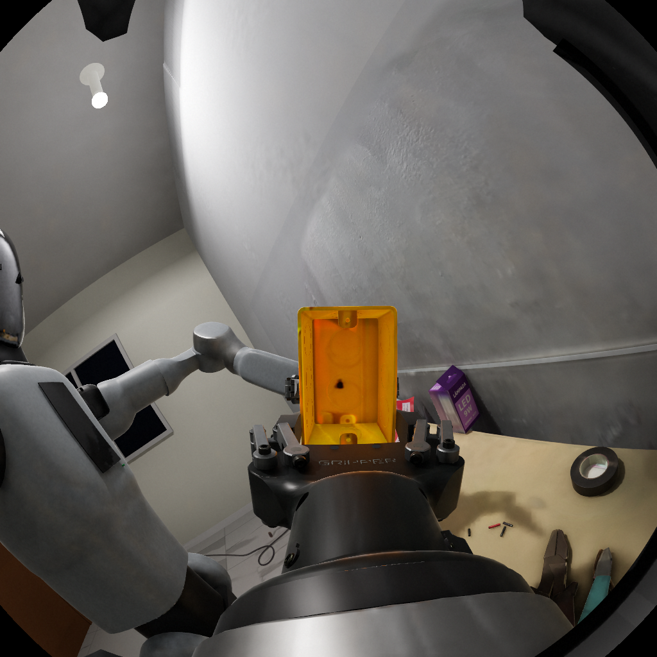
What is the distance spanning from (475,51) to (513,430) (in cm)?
60.3

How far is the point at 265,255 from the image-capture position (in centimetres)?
111.1

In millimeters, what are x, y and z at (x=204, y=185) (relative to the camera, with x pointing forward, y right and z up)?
(1293, -631, 729)

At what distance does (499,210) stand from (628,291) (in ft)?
0.633

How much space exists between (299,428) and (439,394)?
0.413 metres

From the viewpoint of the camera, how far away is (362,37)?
0.293m

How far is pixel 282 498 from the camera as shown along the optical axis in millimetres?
96

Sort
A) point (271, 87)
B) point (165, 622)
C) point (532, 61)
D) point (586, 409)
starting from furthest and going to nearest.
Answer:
1. point (271, 87)
2. point (586, 409)
3. point (165, 622)
4. point (532, 61)

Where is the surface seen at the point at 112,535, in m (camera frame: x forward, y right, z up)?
(0.214, -0.246, -0.236)

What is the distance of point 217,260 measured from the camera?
196.4cm

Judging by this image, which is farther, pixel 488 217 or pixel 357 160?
pixel 357 160

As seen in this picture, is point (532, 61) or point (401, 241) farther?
point (401, 241)

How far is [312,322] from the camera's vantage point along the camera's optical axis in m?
0.239

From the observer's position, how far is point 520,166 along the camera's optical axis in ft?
0.844

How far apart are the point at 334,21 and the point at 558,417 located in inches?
29.23

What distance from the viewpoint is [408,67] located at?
0.285 m

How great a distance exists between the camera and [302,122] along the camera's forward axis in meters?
0.526
